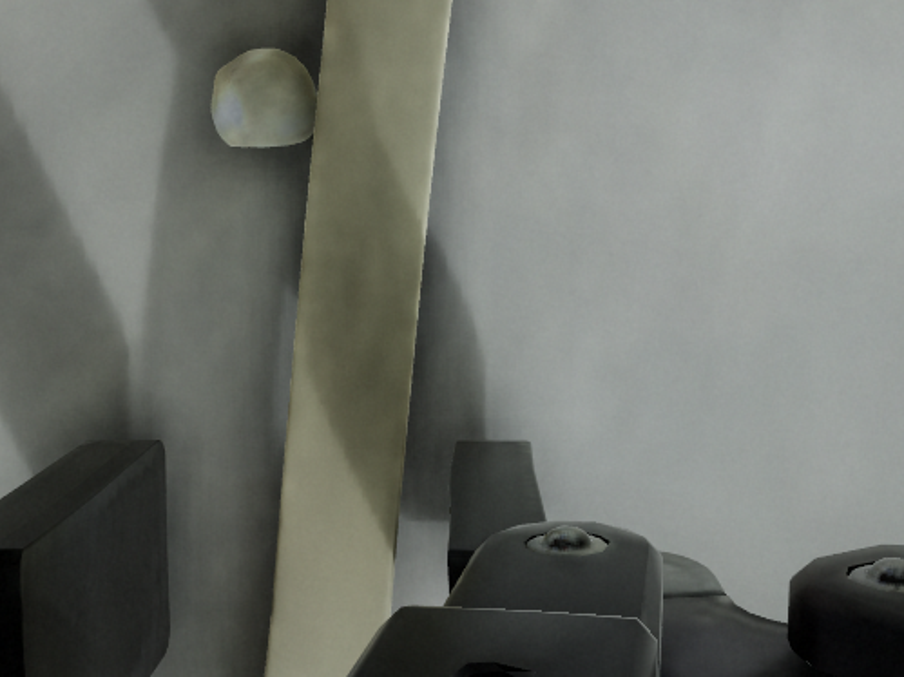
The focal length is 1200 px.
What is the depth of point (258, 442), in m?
0.12
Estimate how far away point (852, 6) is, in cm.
11.9
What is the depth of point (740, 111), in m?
0.12
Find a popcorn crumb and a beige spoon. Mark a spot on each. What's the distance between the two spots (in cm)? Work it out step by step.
Popcorn crumb: at (281, 87), depth ≈ 11.1 cm
Beige spoon: at (363, 147), depth ≈ 11.1 cm
Difference in the image plane ≈ 0.9 cm
Depth difference = 11.1 - 11.1 = 0.0 cm
Total distance = √(difference in the image plane² + depth difference²) = √(0.9² + 0.0²) = 0.9 cm
